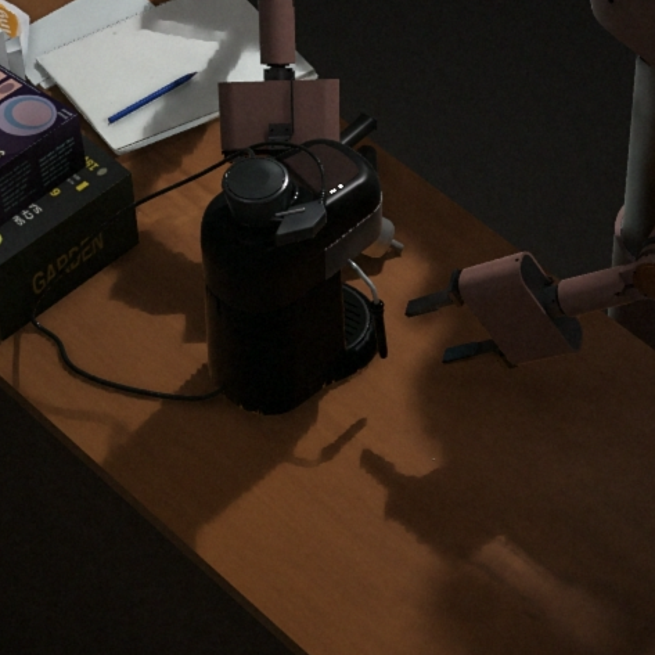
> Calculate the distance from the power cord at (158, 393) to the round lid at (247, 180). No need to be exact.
1 foot
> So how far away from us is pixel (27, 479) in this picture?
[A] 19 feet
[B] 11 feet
B
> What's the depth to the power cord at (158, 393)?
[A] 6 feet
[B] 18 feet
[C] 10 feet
C
